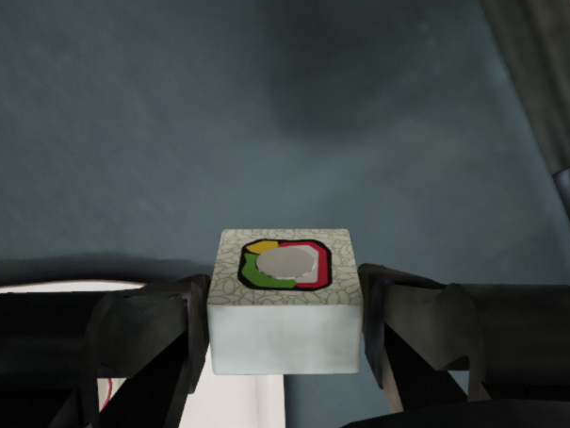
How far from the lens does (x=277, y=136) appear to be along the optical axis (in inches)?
8.08

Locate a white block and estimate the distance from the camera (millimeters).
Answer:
[316,328], 131 millimeters

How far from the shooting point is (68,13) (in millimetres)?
190

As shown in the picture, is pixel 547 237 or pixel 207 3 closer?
pixel 207 3

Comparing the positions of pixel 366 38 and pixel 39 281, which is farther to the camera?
pixel 39 281

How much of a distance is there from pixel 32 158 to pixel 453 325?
0.596 feet

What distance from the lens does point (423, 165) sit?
0.208 m

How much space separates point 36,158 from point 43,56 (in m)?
0.040

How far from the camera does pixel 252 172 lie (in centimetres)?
21.2

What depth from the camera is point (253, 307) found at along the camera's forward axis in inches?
5.06

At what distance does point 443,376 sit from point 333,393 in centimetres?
14.3

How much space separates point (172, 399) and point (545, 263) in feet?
0.554

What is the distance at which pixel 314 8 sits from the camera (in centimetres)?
18.6

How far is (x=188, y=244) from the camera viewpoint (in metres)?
0.225

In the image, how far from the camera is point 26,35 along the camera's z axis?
0.634 feet

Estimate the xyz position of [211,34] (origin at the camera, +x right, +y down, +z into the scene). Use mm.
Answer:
(-26, -63, 191)

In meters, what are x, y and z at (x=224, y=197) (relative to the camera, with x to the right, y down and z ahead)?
(-0.024, -0.007, 0.216)

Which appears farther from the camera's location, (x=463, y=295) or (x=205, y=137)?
(x=205, y=137)
